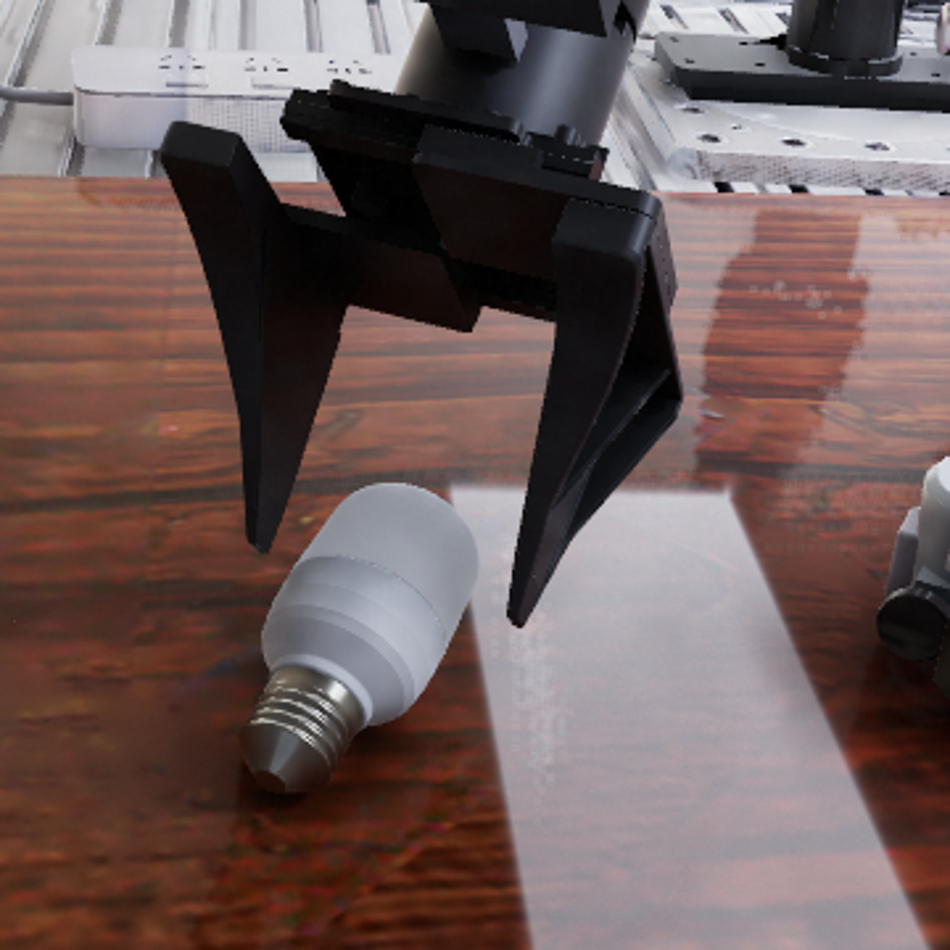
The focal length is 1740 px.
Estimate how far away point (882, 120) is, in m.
0.945
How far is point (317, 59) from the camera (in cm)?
90.3
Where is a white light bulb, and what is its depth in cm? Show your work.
Pixel: (349, 647)
Opposite edges: (266, 788), (435, 493)
Apparent span = sqrt((435 - 266)**2 + (788 - 493)**2) = 340 px
True span ~ 9.4 cm
Depth = focal length * true span / apparent span = 1740 * 9.4 / 340 = 48.1 cm
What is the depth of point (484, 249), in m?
0.444
